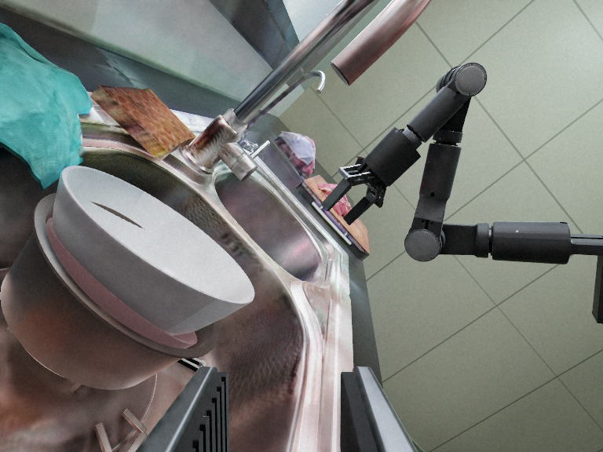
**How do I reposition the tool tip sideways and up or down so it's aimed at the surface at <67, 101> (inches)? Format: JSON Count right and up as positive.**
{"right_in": -8.1, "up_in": 5.5}

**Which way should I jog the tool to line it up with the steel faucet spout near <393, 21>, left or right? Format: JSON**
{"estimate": "right"}

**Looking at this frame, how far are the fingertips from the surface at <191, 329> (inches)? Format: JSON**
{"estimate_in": 8.9}

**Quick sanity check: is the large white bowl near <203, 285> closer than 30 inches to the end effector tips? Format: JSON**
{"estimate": true}

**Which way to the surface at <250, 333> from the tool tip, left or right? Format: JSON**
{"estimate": "left"}

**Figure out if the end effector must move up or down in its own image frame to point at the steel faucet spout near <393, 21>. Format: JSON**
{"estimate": "up"}

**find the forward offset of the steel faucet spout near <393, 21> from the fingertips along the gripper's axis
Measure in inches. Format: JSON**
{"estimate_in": 7.0}

